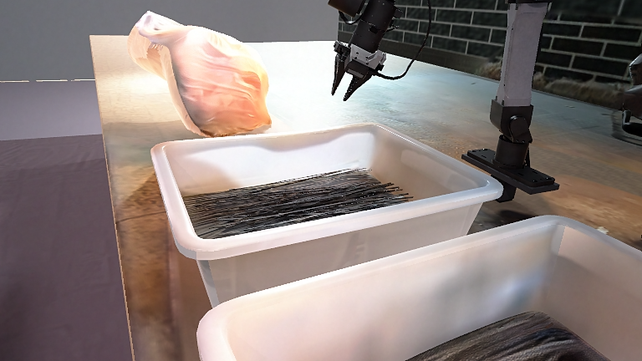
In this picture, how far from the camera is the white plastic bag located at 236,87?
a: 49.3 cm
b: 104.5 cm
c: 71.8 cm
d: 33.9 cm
b
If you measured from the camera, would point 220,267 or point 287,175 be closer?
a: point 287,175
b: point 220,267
b
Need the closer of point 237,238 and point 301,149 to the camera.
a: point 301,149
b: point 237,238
b
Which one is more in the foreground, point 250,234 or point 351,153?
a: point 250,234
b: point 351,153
a
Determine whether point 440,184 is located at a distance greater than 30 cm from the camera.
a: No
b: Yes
b
